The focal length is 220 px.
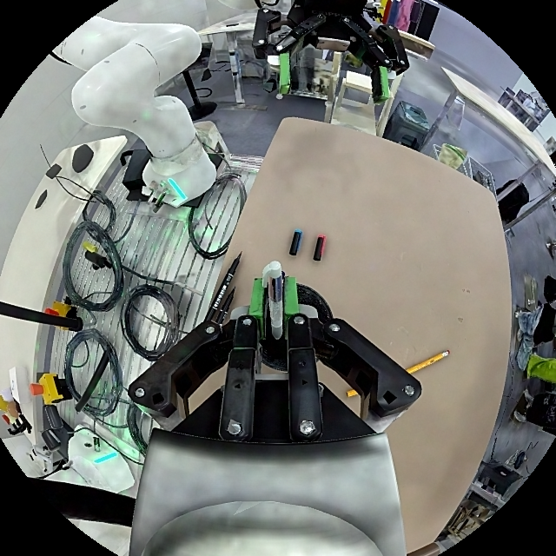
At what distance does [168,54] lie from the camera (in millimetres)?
186

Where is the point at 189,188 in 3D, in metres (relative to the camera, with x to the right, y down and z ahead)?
(-0.210, -0.214, 0.467)

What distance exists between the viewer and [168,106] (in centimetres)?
27.1

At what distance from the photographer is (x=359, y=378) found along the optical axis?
10.1 centimetres

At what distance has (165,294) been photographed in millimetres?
427

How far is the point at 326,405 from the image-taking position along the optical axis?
77mm

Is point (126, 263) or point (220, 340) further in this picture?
point (126, 263)

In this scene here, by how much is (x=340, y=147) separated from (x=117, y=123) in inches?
16.21

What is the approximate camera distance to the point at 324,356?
112 millimetres

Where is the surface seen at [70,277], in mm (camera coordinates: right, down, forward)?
(-630, -1, 462)

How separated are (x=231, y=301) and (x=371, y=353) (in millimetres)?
229

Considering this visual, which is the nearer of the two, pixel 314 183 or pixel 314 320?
pixel 314 320

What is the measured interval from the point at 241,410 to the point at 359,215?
0.339 m

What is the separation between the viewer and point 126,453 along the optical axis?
332mm

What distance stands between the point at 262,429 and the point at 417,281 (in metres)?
0.332

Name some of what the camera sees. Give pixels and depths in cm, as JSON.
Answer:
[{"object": "multicolor pen", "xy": [276, 303], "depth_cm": 15.8}, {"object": "black pen", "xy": [230, 272], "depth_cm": 30.1}]

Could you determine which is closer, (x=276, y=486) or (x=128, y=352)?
(x=276, y=486)

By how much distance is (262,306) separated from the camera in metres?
0.126
